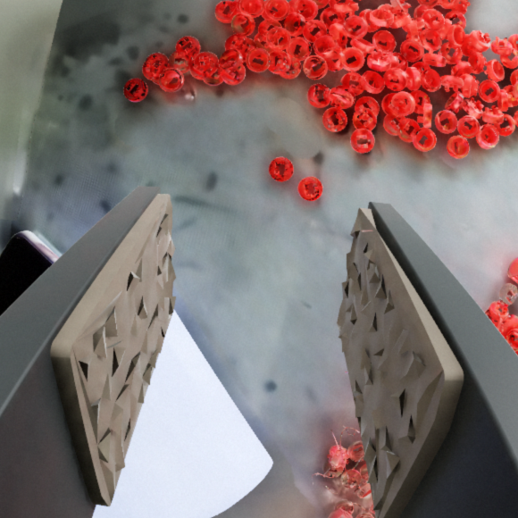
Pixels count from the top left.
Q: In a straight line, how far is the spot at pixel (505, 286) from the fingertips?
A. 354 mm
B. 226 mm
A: B
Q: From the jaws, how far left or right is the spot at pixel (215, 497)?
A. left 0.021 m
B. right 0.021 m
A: A
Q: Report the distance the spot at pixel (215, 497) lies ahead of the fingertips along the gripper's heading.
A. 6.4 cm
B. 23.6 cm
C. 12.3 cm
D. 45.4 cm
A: A
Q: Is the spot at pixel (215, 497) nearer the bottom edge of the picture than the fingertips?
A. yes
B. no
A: A
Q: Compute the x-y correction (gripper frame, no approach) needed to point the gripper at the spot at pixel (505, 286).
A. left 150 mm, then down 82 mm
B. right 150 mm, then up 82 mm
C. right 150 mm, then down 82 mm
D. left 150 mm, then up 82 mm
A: C
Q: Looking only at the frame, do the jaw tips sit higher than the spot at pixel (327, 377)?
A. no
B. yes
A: B
